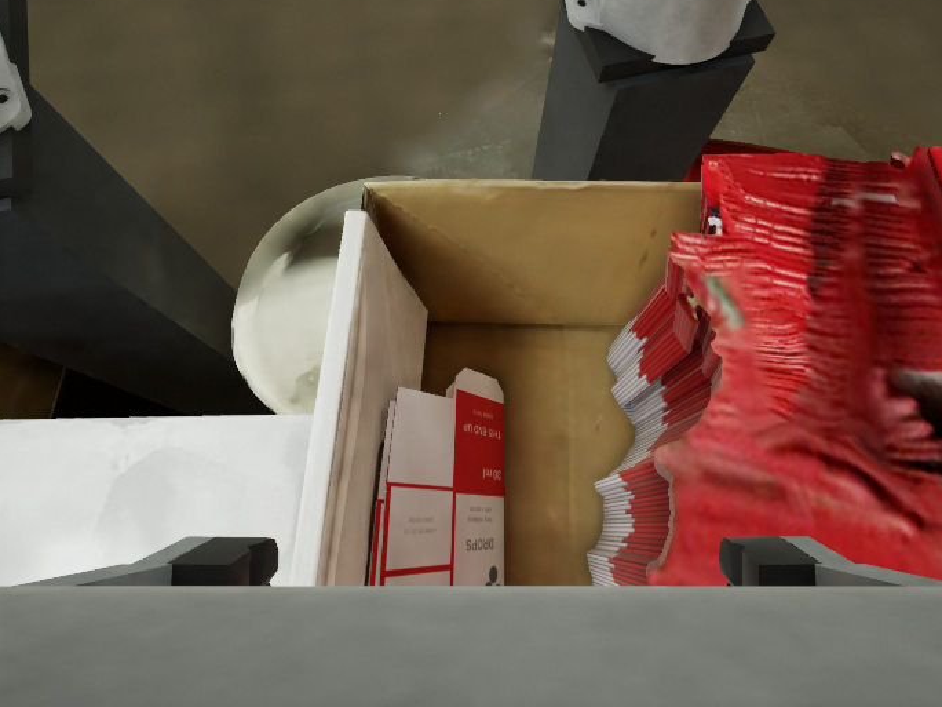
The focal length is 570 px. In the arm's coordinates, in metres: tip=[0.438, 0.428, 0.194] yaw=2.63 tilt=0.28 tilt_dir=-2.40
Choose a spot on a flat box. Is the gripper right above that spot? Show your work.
Flat box: at (449, 454)
Spot straight below the gripper: (479, 542)
Gap right in the image ~ -0.019 m
Gap up in the image ~ 0.048 m
Image right, in the arm's axes = (cos(yaw), sin(yaw)) = (cos(2.63), sin(2.63)) = (-0.872, 0.490)
Image up, in the arm's axes = (-sin(yaw), cos(yaw)) = (-0.490, -0.872)
Move = gap right * image right + gap up * image up = -0.019 * (-0.872, 0.490) + 0.048 * (-0.490, -0.872) = (-0.007, -0.051) m
New position = tip + move = (0.438, 0.428) + (-0.007, -0.051) = (0.431, 0.377) m
Distance to move = sqrt((-0.007)**2 + (-0.051)**2) = 0.051 m
Lined up (within 0.02 m)? 0.051 >= 0.02, so no
